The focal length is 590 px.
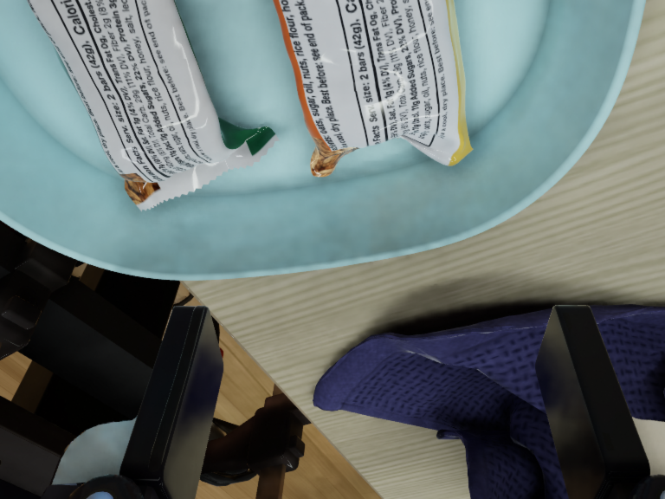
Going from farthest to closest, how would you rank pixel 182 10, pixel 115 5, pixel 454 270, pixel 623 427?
pixel 454 270 > pixel 182 10 > pixel 115 5 > pixel 623 427

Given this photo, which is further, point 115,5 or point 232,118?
point 232,118

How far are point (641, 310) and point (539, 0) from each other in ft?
0.444

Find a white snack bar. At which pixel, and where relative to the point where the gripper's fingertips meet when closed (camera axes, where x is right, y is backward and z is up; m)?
(108, 68), offset (-0.063, -0.008, 0.055)

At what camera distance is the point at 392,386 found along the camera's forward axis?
27.2 cm

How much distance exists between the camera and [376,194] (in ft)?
0.614

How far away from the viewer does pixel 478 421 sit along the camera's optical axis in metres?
0.279

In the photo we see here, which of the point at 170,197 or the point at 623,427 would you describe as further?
the point at 170,197

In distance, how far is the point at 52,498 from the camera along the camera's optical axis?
0.095m

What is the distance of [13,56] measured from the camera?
0.171m

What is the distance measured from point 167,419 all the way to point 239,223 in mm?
101

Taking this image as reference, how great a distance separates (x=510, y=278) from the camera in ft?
0.743

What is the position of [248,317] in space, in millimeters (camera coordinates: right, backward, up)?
(-35, -248, -28)

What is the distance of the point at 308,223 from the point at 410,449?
17.9 cm

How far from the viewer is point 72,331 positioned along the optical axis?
1.005 ft

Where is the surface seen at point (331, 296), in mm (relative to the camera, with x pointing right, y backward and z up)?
(0, -238, -19)

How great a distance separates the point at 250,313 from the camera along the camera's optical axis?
0.247 meters

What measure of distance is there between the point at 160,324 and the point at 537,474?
1.111 feet
